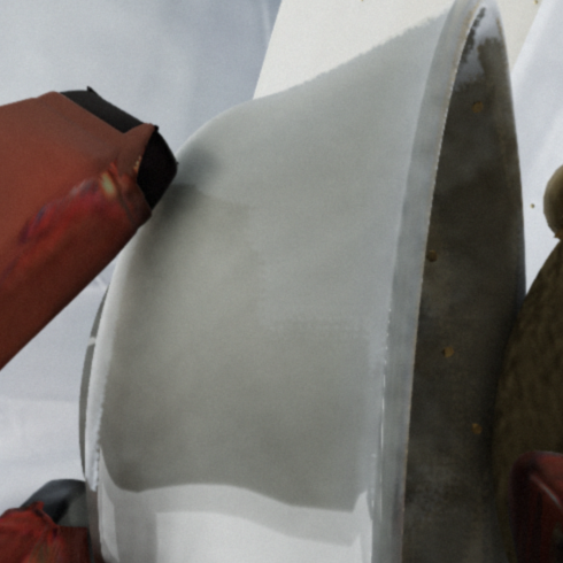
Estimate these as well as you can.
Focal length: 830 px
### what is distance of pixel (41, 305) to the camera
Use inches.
3.6 inches

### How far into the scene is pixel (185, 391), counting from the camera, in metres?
0.089 metres

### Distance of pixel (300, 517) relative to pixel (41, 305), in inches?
1.4 inches

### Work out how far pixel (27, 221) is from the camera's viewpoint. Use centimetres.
8.9 centimetres

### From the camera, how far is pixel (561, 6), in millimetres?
192 millimetres

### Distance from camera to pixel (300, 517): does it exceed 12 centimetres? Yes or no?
no

